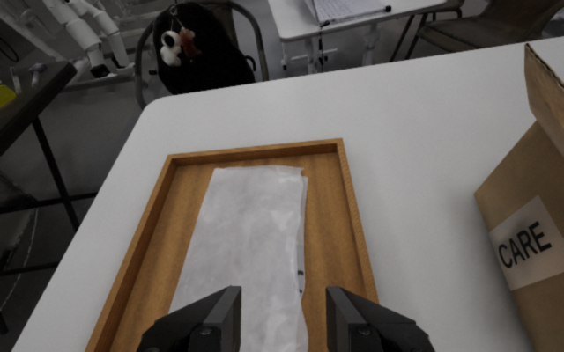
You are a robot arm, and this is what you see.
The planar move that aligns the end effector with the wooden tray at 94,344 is 14.9 cm to the left and 5.6 cm down.
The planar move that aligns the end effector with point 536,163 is 18.2 cm to the right and 8.2 cm up.
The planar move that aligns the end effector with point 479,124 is 25.5 cm to the right and 15.9 cm up.
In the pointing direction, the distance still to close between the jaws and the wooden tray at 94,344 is 8.4 cm.
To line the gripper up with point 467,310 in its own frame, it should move 14.6 cm to the right and 3.0 cm down.
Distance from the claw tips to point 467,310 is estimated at 17.0 cm.
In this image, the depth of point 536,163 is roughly 16.5 cm.
